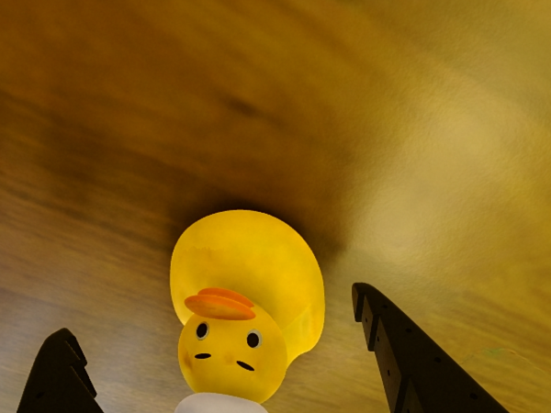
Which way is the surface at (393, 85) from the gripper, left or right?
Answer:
right
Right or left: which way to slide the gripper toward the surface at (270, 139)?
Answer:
left
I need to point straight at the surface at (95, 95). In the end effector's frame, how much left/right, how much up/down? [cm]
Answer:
left 6.1 centimeters and up 5.7 centimeters
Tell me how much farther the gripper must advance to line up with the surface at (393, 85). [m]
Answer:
0.010 meters
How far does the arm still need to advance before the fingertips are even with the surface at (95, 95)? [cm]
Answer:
1.3 centimeters
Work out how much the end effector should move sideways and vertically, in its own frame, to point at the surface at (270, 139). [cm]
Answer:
left 1.2 centimeters and up 4.5 centimeters
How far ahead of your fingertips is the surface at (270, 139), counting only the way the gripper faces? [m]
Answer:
0.012 meters
